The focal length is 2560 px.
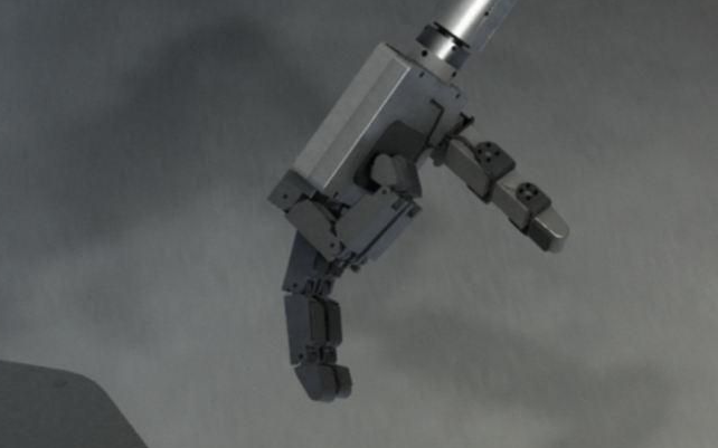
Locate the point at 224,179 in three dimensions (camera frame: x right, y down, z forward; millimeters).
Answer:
(-184, -61, 3498)

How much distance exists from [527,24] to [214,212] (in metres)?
0.616

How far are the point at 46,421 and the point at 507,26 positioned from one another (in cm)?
143.8

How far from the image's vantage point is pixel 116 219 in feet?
11.275

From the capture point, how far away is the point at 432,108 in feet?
6.498

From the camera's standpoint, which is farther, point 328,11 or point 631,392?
point 328,11

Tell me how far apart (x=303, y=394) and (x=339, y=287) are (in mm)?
207

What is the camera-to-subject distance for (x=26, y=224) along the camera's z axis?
11.268 feet

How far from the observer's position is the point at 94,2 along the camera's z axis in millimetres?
3842

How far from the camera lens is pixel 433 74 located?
195.3 centimetres

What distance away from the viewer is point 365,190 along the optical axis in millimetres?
1977

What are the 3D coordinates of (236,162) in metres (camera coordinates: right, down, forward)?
(-0.169, -0.085, 3.527)

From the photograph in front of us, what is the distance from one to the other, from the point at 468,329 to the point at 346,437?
9.73 inches

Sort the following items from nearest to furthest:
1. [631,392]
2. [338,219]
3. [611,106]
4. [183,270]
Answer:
1. [338,219]
2. [631,392]
3. [183,270]
4. [611,106]

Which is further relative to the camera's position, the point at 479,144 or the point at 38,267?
the point at 38,267

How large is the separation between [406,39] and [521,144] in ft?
0.993

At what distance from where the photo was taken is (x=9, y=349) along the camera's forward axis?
3.239 m

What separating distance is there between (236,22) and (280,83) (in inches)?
6.67

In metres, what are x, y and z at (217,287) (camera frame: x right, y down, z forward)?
(-0.183, 0.083, 3.321)

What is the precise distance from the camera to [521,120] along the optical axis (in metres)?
3.585

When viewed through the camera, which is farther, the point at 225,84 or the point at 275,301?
the point at 225,84

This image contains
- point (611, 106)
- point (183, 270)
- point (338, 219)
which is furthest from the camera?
point (611, 106)

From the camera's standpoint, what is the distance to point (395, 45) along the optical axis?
12.253 ft
